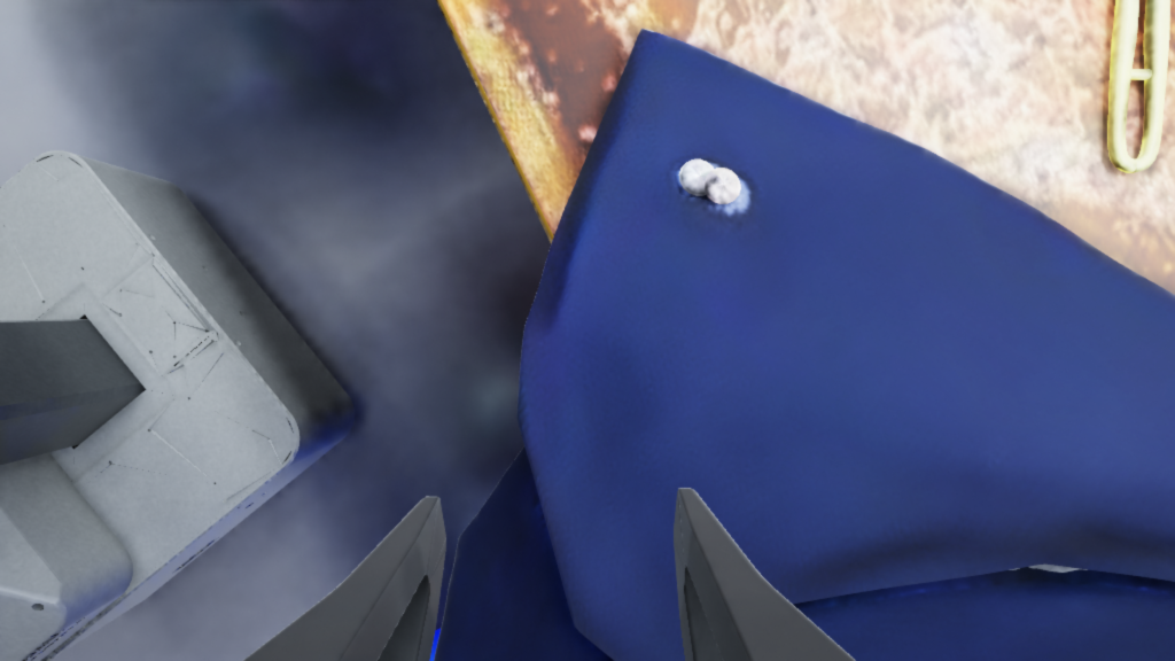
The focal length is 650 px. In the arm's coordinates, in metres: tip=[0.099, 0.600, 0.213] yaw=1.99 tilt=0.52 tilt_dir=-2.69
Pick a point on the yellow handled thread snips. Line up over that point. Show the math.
Yellow handled thread snips: pixel (1126, 30)
Where the gripper would land: (580, 406)
Error right in the picture ≈ 0.229 m
Error up in the picture ≈ 0.160 m
Picture right, in the arm's axes = (cos(yaw), sin(yaw)) = (cos(1.99), sin(1.99)) = (-0.407, 0.913)
Picture up, in the arm's axes = (-sin(yaw), cos(yaw)) = (-0.913, -0.407)
Move = error right * picture right + error up * picture up = 0.229 * (-0.407, 0.913) + 0.160 * (-0.913, -0.407) = (-0.239, 0.144) m
New position = tip + move = (0.099, 0.600) + (-0.239, 0.144) = (-0.140, 0.744) m
Distance to move = sqrt((-0.239)^2 + 0.144^2) = 0.279 m
Lined up before moving (within 0.02 m)? 0.279 >= 0.02, so no
